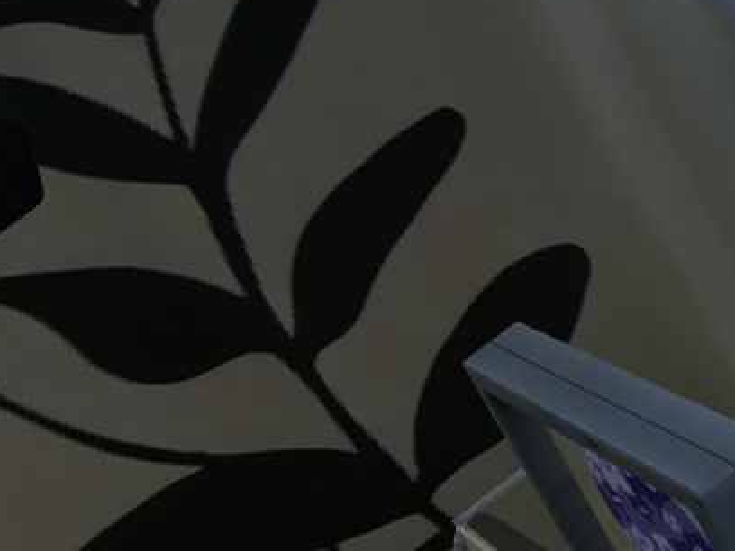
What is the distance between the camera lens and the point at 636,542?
34.4 cm

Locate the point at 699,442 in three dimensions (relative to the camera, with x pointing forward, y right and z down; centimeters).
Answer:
(27.4, 6.8, 3.4)

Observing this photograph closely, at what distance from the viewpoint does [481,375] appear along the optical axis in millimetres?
345

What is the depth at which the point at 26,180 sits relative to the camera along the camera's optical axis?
0.751 feet

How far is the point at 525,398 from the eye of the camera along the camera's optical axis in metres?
0.324

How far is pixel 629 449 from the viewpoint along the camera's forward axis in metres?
0.284

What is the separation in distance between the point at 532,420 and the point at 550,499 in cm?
2.4

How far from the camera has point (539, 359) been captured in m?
0.335

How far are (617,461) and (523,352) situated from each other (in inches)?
2.21

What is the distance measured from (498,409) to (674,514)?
6.4 centimetres

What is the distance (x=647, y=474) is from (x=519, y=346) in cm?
7.3

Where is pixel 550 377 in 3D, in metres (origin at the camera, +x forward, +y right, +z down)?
(0.325, 0.044, 0.024)

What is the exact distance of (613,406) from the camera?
0.301 m

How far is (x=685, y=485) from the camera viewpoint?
0.867ft

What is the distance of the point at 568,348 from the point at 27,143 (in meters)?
0.153

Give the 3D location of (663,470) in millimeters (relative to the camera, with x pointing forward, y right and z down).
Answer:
(272, 60, 39)

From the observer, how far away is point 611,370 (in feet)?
1.029
